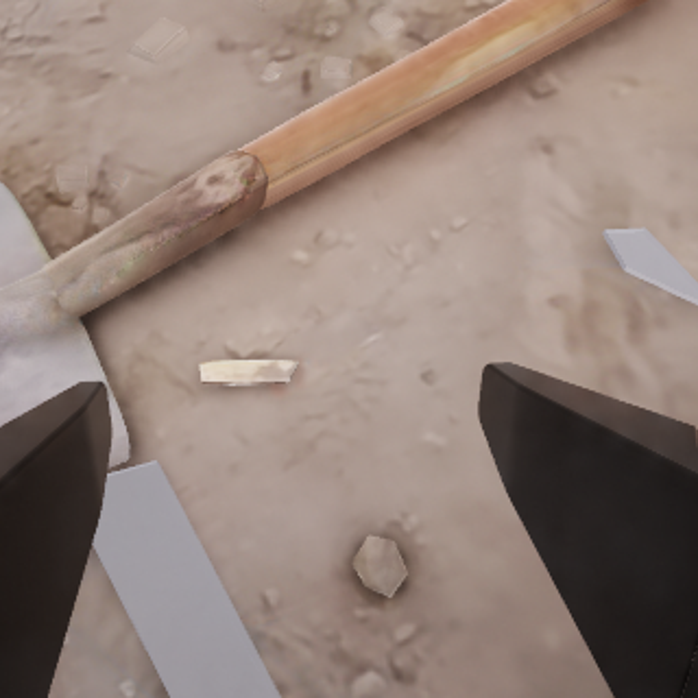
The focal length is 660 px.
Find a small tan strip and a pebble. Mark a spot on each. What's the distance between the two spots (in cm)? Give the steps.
Small tan strip: pixel (210, 378), depth ~ 37.4 cm
Pebble: pixel (378, 566), depth ~ 32.3 cm
Difference in the image plane ~ 12.4 cm
Depth difference = 37.4 - 32.3 = 5.1 cm
Total distance = sqrt(difference in the image plane**2 + depth difference**2) = sqrt(12.4**2 + 5.1**2) = 13.4 cm
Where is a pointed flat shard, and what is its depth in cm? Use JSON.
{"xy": [651, 256], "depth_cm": 37.0}
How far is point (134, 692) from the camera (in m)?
0.327
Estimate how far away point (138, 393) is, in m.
0.381
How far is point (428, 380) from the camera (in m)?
0.364
